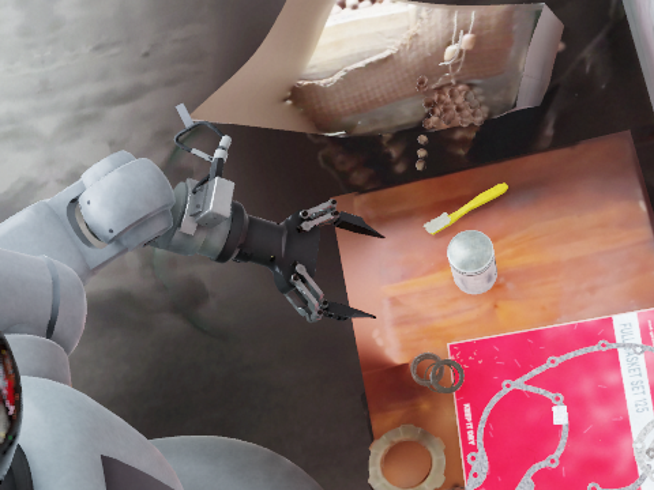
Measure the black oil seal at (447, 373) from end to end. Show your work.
True span ≈ 4.1 cm
Edges: (447, 359), (447, 393)
Span in the image = 393 − 359 = 34 px
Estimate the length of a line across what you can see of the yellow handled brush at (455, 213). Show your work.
True span ≈ 12.0 cm
Edges: (426, 231), (505, 184)
Span in the image = √((505 − 426)² + (231 − 184)²) = 92 px
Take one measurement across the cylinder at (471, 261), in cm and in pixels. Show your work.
True span ≈ 5.5 cm
Edges: (451, 267), (494, 256)
Span in the image = √((494 − 451)² + (267 − 256)²) = 44 px
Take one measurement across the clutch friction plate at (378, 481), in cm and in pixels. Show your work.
True span ≈ 9.1 cm
Edges: (369, 456), (445, 456)
Span in the image = 445 − 369 = 76 px
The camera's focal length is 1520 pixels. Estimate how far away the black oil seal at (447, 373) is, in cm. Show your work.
Depth = focal length × true span ÷ span in the image = 1520 × 4.1 ÷ 34 = 183.3 cm
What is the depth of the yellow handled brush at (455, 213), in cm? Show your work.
Depth = focal length × true span ÷ span in the image = 1520 × 12.0 ÷ 92 = 198.3 cm
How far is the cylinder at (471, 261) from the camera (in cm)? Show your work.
Depth = focal length × true span ÷ span in the image = 1520 × 5.5 ÷ 44 = 190.0 cm
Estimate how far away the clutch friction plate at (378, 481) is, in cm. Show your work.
Depth = focal length × true span ÷ span in the image = 1520 × 9.1 ÷ 76 = 182.0 cm
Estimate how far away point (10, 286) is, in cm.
129.8
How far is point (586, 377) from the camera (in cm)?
182.7
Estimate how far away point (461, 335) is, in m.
1.874
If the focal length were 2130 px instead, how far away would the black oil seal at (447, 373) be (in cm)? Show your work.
Depth = focal length × true span ÷ span in the image = 2130 × 4.1 ÷ 34 = 256.9 cm
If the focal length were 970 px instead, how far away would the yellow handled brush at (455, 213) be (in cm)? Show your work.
Depth = focal length × true span ÷ span in the image = 970 × 12.0 ÷ 92 = 126.5 cm
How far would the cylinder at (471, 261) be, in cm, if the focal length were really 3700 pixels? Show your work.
Depth = focal length × true span ÷ span in the image = 3700 × 5.5 ÷ 44 = 462.5 cm
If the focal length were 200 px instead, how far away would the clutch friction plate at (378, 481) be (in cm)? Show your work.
Depth = focal length × true span ÷ span in the image = 200 × 9.1 ÷ 76 = 23.9 cm
